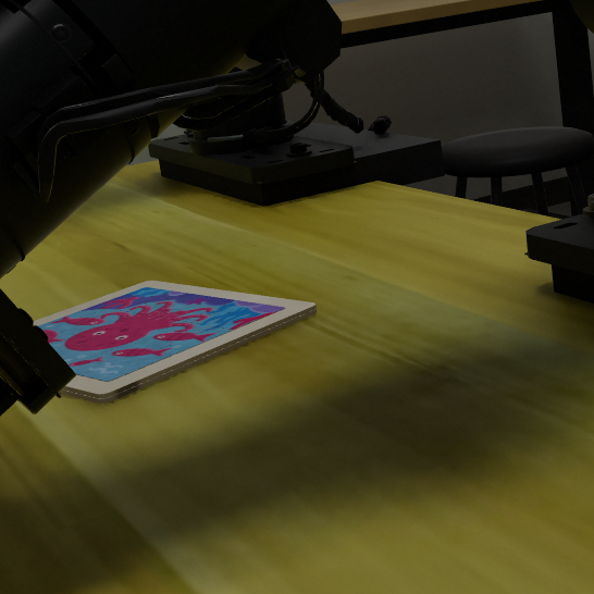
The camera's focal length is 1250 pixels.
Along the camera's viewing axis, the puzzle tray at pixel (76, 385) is 46 centimetres out.
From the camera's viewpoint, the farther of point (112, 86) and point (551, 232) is point (551, 232).
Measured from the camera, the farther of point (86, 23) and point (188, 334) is point (188, 334).
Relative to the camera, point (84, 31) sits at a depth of 30 centimetres.
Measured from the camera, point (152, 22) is 29 centimetres away.
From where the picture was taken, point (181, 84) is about 28 centimetres away.
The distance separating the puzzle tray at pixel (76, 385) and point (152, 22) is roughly 20 centimetres.
